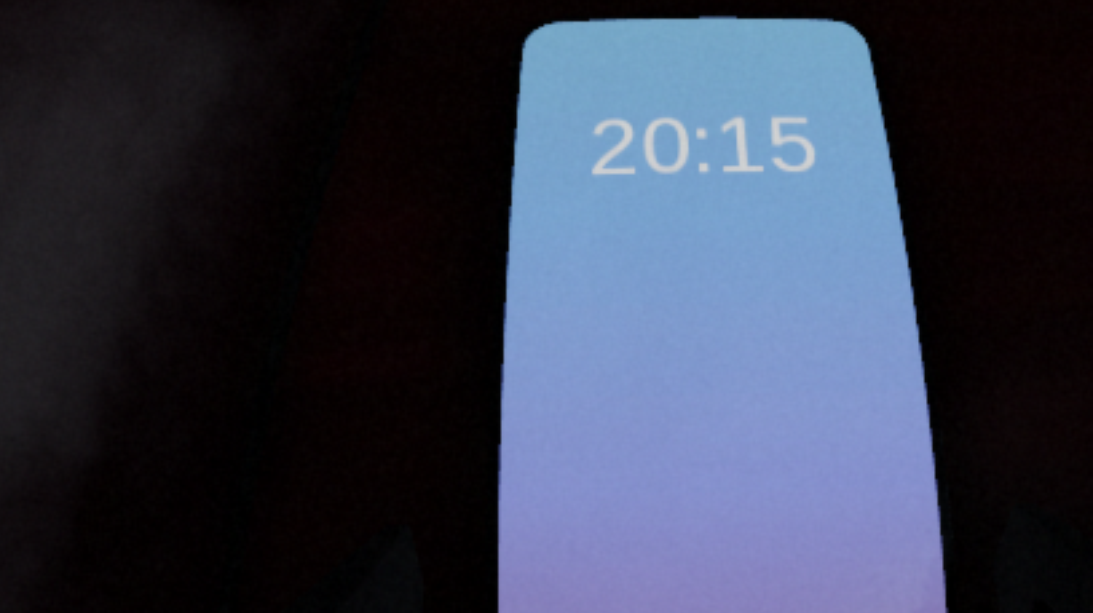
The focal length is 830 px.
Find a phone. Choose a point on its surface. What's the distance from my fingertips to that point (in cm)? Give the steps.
Where the fingertips would meet: at (714, 550), depth ≈ 11.9 cm
Phone: at (788, 552), depth ≈ 12.8 cm
Ahead = object depth - fingertip depth = 12.8 - 11.9 = 0.9 cm
Right of the fingertips ≈ 1.2 cm
Down from the fingertips ≈ 0.3 cm
Distance = √(ahead² + right² + down²) = √(0.9² + 1.2² + 0.3²) = 1.5 cm
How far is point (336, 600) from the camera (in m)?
0.090
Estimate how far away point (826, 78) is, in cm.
15.7
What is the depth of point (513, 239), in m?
0.145
